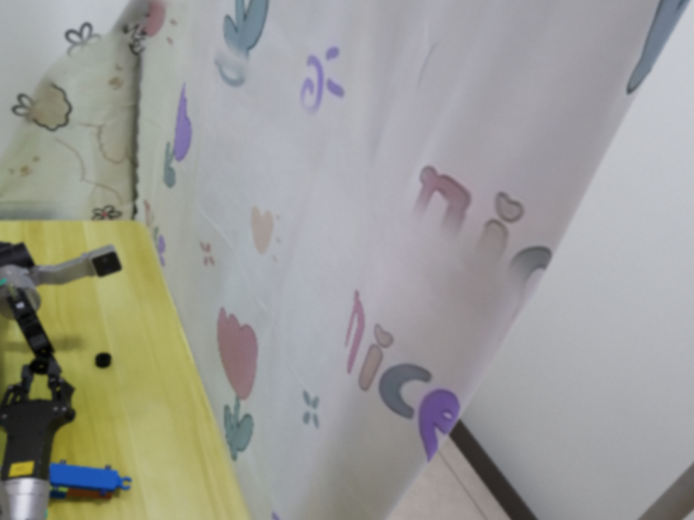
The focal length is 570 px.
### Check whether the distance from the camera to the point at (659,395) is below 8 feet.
yes

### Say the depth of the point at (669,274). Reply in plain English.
The point at (669,274) sits 4.7 feet from the camera.

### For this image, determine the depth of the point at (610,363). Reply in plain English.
The point at (610,363) lies at roughly 5.2 feet from the camera.

